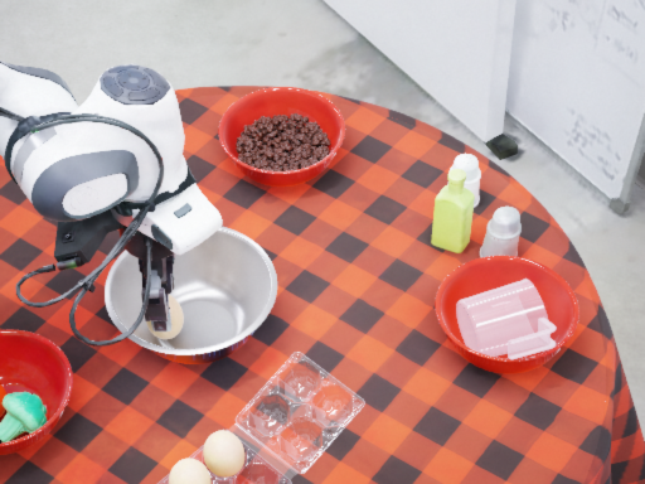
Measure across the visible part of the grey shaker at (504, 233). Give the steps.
Actual size: about 4.0 cm
Opposite edges: (486, 230), (518, 236)
Size in pixels = sqrt((518 - 486)^2 + (236 - 230)^2) = 33 px
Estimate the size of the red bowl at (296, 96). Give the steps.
Actual size: about 16.0 cm
Opposite edges: (219, 136), (343, 136)
Size in pixels = 343 - 219 = 124 px
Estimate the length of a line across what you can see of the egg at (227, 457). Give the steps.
Actual size: about 5.0 cm
Opposite edges: (207, 438), (239, 469)
Size in pixels = sqrt((239 - 207)^2 + (469 - 438)^2) = 45 px
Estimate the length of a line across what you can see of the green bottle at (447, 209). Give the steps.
Actual size: about 4.5 cm
Opposite edges: (434, 208), (472, 212)
Size in pixels = sqrt((472 - 434)^2 + (212 - 208)^2) = 38 px
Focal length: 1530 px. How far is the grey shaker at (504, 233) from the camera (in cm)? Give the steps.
Distance = focal length * actual size / size in pixels = 1530 * 4.0 / 33 = 185.5 cm
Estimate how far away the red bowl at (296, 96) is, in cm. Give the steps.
Distance = focal length * actual size / size in pixels = 1530 * 16.0 / 124 = 197.4 cm
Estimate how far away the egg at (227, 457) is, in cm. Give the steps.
Distance = focal length * actual size / size in pixels = 1530 * 5.0 / 45 = 170.0 cm
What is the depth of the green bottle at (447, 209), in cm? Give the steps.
Distance = focal length * actual size / size in pixels = 1530 * 4.5 / 38 = 181.2 cm
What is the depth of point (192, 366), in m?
1.778
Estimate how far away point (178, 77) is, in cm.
322.6
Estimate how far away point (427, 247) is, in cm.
189.9
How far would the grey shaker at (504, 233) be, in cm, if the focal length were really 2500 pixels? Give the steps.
Distance = focal length * actual size / size in pixels = 2500 * 4.0 / 33 = 303.0 cm
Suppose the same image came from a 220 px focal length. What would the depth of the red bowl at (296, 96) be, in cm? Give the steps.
Distance = focal length * actual size / size in pixels = 220 * 16.0 / 124 = 28.4 cm
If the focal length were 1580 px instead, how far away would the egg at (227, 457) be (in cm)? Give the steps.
Distance = focal length * actual size / size in pixels = 1580 * 5.0 / 45 = 175.6 cm
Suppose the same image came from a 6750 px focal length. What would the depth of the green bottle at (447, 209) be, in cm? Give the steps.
Distance = focal length * actual size / size in pixels = 6750 * 4.5 / 38 = 799.3 cm
